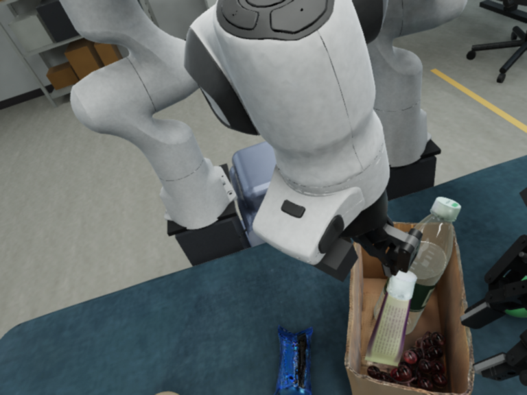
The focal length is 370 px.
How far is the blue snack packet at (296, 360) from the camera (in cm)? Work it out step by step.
Physical span ≈ 4.9 cm
Endpoints: (279, 360), (310, 360)
Apparent span = 310 - 279 = 31 px
Distance = focal length * physical span / apparent span = 370 * 4.9 / 31 = 58.5 cm
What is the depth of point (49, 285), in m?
1.93
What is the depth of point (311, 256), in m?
0.28
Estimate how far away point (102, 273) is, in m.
1.90
